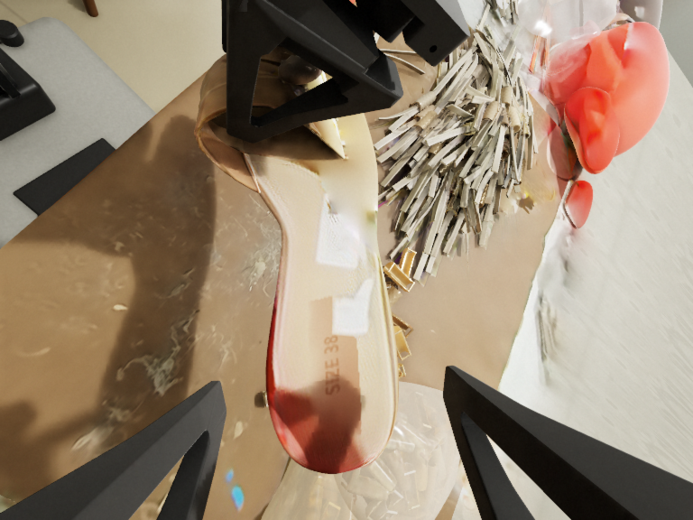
(1) How far does the gold buckle at x=397, y=275 sit from the gripper fingertips? Give it in cm. Return JSON.
Solution: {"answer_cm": 23.8}
(2) is it lined up with the spot at pixel x=221, y=246 within 4.4 centimeters or not
Return JSON.
Solution: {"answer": false}
(3) After a 12 centimeters push forward along its pointing axis, is the end effector still shy of the spot at pixel x=221, y=246? Return JSON.
Solution: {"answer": true}
(4) If you want to line up with the spot at pixel x=56, y=363, is it a left or a right move? Return JSON.
Solution: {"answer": "left"}
